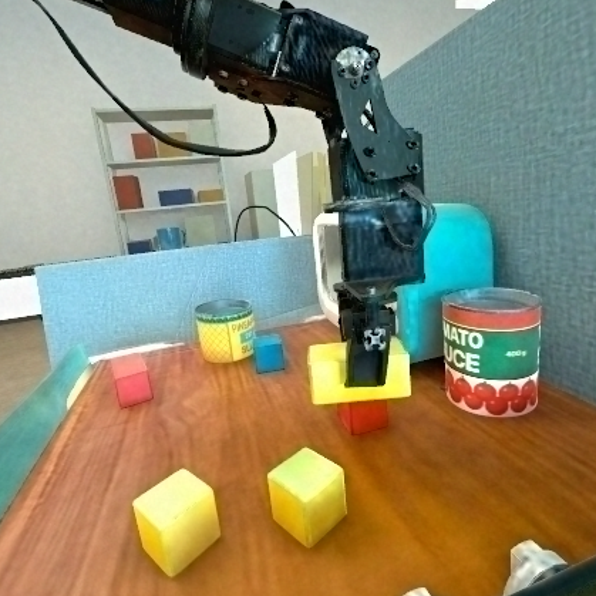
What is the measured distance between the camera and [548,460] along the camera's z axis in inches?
8.84

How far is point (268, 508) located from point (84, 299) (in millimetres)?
526

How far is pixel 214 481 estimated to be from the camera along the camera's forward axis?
0.238 meters

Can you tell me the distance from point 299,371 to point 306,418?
85mm

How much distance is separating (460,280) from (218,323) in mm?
245

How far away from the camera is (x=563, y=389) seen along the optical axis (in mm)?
299

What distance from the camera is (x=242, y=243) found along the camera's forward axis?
66.4 centimetres

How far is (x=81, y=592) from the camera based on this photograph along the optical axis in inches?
6.97

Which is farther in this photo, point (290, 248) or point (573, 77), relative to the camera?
point (290, 248)

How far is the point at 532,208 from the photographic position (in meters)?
0.297

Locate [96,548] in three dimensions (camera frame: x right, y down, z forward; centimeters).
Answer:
(-10.5, 13.1, 20.0)

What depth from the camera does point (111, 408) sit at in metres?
0.343

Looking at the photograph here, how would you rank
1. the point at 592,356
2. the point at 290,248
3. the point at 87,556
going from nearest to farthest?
the point at 87,556, the point at 592,356, the point at 290,248

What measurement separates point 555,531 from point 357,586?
9.9 centimetres

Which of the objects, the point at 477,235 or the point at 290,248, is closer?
the point at 477,235

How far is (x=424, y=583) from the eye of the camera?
0.163 meters

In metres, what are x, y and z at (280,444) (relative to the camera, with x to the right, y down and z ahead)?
(-0.012, 0.104, 0.267)
